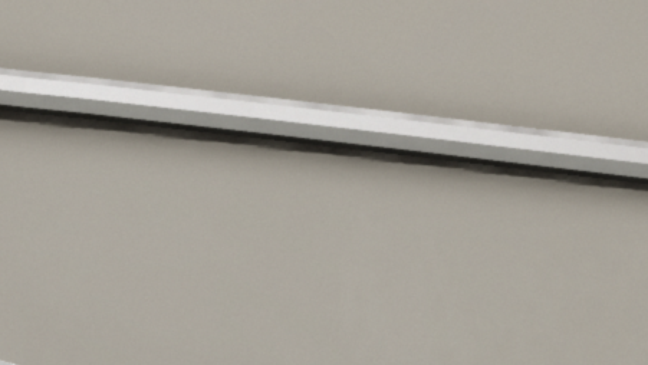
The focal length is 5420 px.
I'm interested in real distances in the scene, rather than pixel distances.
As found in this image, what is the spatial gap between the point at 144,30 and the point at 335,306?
70mm

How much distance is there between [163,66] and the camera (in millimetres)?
846

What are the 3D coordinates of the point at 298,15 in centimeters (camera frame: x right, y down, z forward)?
(-0.4, -2.6, 85.6)

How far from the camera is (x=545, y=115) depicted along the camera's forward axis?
2.751 feet

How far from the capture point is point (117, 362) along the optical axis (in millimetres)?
795

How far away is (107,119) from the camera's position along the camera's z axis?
0.833 metres

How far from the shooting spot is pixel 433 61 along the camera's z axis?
848 millimetres

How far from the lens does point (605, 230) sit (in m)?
0.819

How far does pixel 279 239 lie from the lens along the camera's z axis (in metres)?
0.816

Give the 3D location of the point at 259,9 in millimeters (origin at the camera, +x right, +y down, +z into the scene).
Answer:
(-10, -27, 857)

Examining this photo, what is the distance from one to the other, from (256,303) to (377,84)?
0.054 m

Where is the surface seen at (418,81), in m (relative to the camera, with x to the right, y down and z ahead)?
(0.015, -0.016, 0.844)

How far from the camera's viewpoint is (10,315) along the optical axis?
80.3cm

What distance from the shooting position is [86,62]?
2.778 ft
